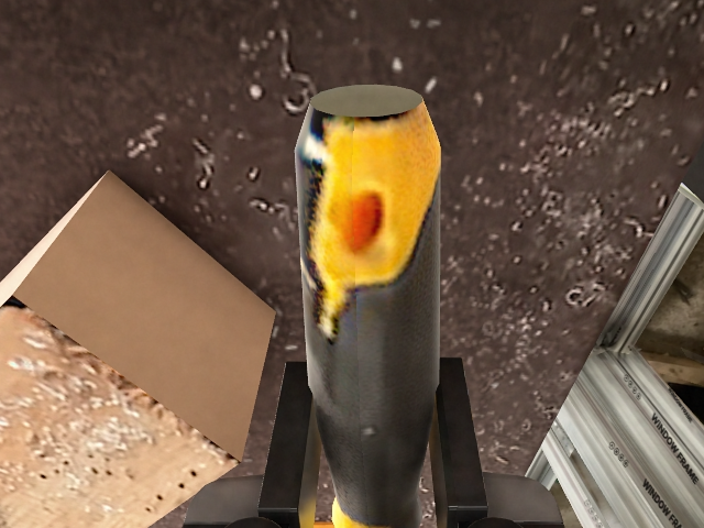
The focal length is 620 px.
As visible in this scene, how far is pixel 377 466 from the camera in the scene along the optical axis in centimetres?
12.3

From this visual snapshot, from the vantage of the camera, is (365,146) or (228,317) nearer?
(365,146)

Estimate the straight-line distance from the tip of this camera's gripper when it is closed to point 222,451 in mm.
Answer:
92

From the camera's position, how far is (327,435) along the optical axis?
124 millimetres

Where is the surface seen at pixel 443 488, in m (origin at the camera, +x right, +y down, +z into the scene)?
(0.016, 0.039, 0.106)

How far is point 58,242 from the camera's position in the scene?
201 millimetres

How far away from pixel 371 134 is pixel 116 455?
0.551ft

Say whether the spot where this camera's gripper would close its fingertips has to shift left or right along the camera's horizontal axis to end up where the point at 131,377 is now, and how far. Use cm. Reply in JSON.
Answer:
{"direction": "left", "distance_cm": 7.3}

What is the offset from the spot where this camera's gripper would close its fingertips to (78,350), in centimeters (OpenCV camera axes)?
(-8.6, -0.4, 5.1)

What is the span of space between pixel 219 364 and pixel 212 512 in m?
0.127

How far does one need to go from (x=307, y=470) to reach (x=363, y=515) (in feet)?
0.098

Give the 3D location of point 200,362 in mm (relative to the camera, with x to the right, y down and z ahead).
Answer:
(-53, 35, 221)

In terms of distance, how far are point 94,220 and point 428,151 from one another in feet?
0.523

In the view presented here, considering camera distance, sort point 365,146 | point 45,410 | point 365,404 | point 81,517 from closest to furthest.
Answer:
point 365,146 → point 365,404 → point 45,410 → point 81,517

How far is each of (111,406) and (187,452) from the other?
0.029m

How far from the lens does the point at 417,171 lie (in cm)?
9.4

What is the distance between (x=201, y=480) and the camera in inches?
8.51

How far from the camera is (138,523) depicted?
0.752 feet

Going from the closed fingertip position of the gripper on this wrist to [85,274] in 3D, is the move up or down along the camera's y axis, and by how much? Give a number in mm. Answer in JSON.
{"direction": "up", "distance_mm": 26}

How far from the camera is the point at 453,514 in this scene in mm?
101

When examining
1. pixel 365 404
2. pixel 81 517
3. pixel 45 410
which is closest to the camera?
pixel 365 404

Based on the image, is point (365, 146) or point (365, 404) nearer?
point (365, 146)

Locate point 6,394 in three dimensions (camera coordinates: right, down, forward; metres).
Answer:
(-0.108, 0.041, 0.199)

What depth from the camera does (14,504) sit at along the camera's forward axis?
0.741ft

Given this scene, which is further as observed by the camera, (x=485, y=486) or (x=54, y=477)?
(x=54, y=477)

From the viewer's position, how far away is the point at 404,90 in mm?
101

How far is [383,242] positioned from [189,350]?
0.142 metres
